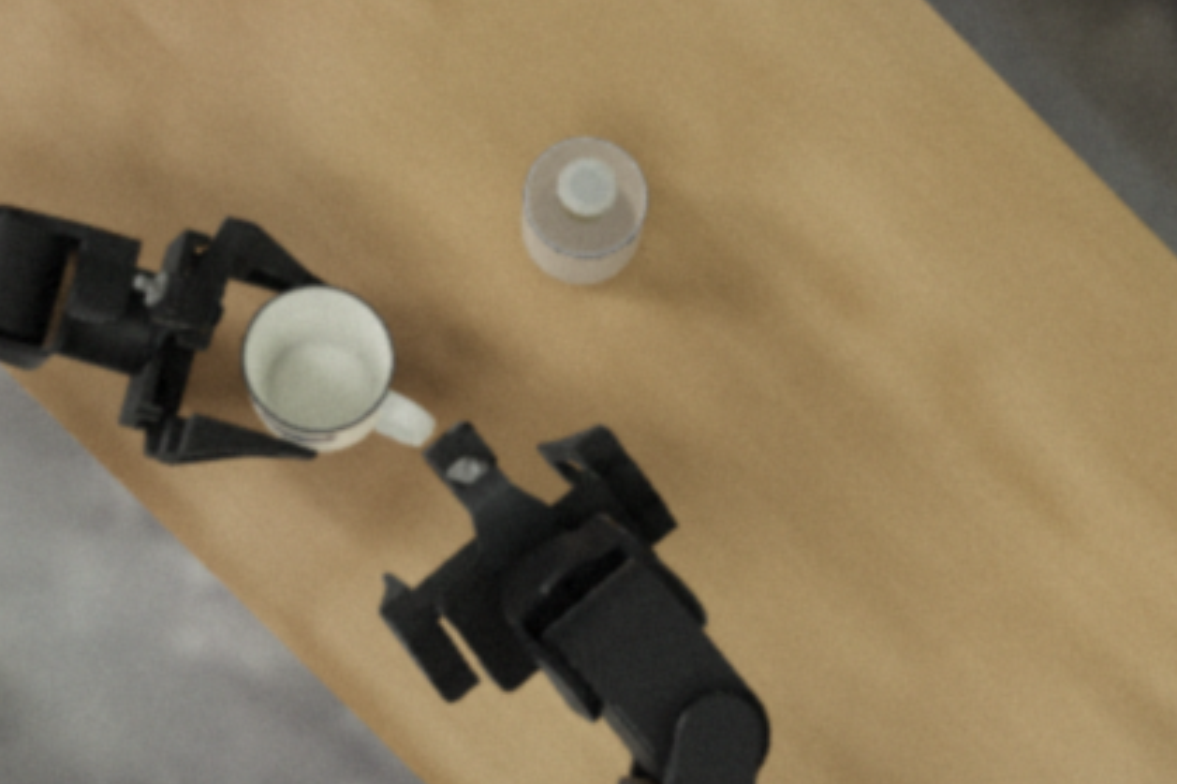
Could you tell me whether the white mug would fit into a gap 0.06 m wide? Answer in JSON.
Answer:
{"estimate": false}
